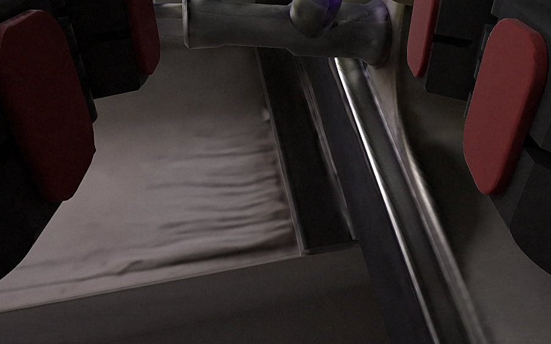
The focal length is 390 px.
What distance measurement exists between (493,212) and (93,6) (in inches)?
8.61

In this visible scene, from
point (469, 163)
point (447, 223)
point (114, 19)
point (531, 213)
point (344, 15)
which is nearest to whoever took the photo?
point (531, 213)

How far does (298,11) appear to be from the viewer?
0.217 meters

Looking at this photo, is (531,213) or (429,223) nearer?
(531,213)

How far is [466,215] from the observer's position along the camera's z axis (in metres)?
0.216

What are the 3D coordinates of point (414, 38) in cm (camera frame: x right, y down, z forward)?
(5.4, -5.1, 14.1)

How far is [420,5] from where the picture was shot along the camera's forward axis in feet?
0.442

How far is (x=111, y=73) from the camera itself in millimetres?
130

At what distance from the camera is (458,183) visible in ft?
0.741

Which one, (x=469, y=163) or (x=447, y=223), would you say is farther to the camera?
(x=447, y=223)

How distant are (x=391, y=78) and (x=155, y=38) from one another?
0.151 m

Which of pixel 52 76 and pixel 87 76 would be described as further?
pixel 87 76

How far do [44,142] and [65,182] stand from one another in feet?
0.033

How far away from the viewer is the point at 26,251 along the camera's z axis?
7.4 cm

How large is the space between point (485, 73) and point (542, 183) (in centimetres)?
3.0

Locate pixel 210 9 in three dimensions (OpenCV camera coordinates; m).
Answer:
(-0.036, -0.094, 0.224)

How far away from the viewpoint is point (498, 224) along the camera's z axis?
0.212 m

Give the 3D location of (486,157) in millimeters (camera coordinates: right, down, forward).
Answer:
(45, -3, 78)

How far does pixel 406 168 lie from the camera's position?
0.238m

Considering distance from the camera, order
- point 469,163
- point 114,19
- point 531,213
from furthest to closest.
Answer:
point 114,19
point 469,163
point 531,213

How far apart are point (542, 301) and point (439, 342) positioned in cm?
5.8

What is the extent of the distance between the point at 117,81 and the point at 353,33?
6.14 inches

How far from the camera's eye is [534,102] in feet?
0.205
